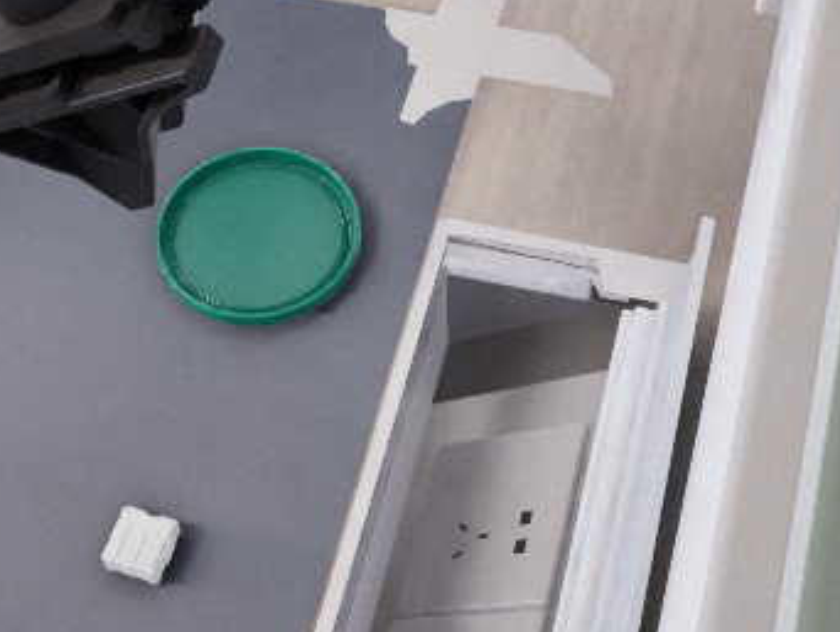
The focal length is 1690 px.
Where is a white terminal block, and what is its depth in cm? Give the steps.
Position in the image: (153, 549)
Edge pixels: (110, 534), (171, 554)
Span in the image = sqrt((171 - 110)^2 + (554 - 534)^2) = 64 px
True span: about 2.5 cm
Depth = focal length * true span / span in the image = 1690 * 2.5 / 64 = 66.0 cm
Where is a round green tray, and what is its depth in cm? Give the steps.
Position in the image: (256, 205)
Edge pixels: (155, 237), (361, 237)
Span in the image = 361 - 155 = 206 px
True span: about 9.2 cm
Depth = focal length * true span / span in the image = 1690 * 9.2 / 206 = 75.5 cm
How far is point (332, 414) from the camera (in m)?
0.705
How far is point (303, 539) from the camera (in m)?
0.675
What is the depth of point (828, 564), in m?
0.203
